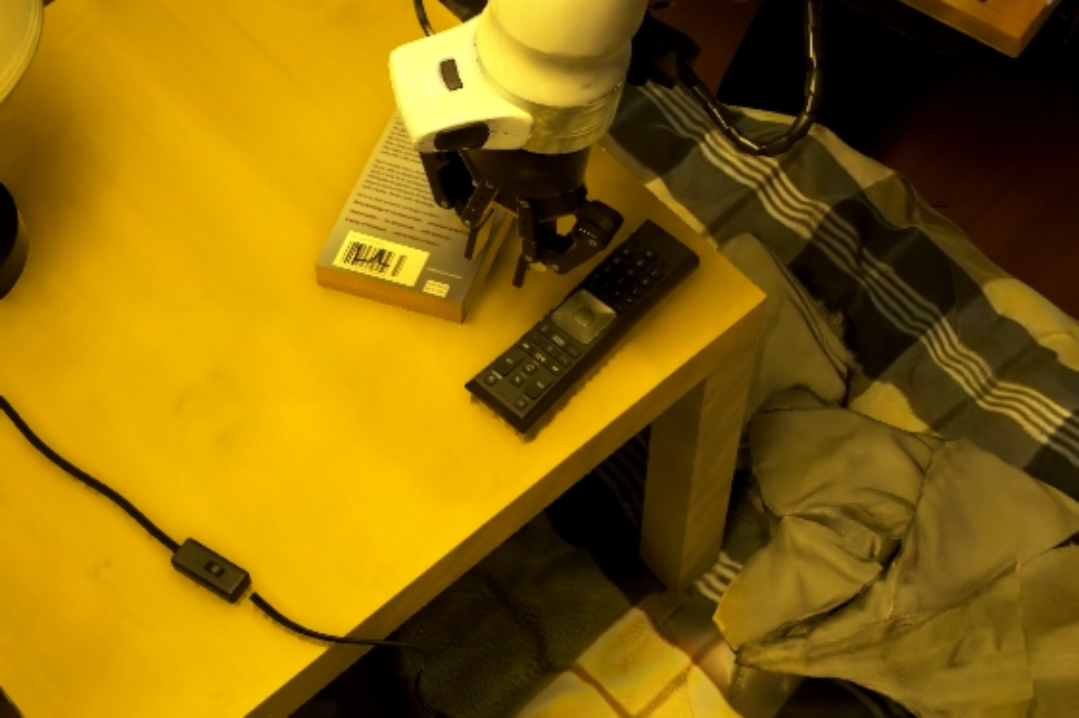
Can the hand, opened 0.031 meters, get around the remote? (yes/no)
no
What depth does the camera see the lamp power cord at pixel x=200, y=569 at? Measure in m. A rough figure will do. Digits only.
1.3
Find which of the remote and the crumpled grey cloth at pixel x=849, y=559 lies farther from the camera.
crumpled grey cloth
